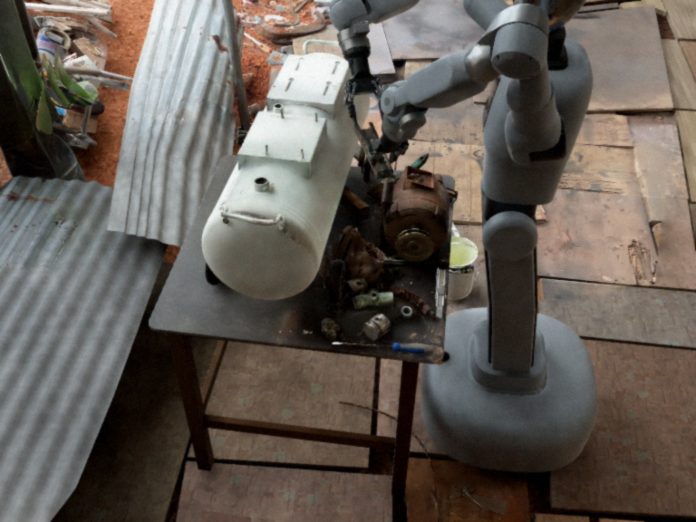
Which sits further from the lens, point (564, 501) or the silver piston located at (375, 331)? point (564, 501)
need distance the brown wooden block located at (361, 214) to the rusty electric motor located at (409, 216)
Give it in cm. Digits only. 24
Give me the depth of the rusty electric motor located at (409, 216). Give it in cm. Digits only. 209
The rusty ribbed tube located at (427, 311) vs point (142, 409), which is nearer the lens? rusty ribbed tube located at (427, 311)
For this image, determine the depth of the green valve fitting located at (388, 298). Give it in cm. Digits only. 204
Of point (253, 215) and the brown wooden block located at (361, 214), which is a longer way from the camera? brown wooden block located at (361, 214)
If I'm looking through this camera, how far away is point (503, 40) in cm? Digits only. 134
